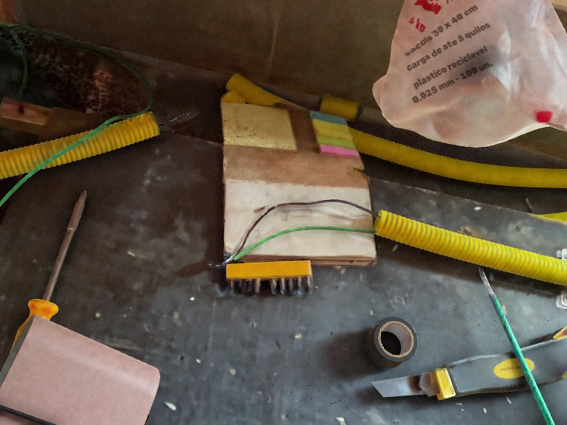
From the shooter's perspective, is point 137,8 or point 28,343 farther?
point 137,8

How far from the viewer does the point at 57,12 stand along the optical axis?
72.3cm

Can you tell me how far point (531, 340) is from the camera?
592 mm

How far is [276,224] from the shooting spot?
0.595 metres

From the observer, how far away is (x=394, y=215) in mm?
596

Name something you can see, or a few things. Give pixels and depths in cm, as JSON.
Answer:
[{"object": "yellow handled screwdriver", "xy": [44, 309], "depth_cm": 51.7}, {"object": "black tape roll", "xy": [383, 356], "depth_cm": 53.6}, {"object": "flat rectangular slab", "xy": [291, 167], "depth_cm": 62.7}, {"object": "short yellow conduit", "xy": [128, 136], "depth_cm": 59.9}, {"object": "long yellow conduit", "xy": [430, 159], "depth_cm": 73.6}, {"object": "green screwdriver", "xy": [483, 277], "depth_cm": 58.9}]

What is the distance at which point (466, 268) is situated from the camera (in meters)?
0.614

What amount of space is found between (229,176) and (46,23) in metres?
0.325

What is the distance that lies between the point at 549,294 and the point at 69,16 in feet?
1.982

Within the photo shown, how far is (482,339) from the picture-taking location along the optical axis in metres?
0.586

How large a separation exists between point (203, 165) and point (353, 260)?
173mm

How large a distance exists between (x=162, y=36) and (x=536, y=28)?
0.435 metres

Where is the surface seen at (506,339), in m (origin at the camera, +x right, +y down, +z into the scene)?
(0.209, 0.119, 0.589)

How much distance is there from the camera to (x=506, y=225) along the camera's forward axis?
0.641 metres

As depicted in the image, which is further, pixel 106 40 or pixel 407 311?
pixel 106 40

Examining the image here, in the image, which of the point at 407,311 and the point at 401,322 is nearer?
the point at 401,322

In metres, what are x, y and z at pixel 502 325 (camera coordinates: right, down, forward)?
(0.199, 0.102, 0.570)

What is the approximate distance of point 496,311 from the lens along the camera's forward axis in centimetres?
57.6
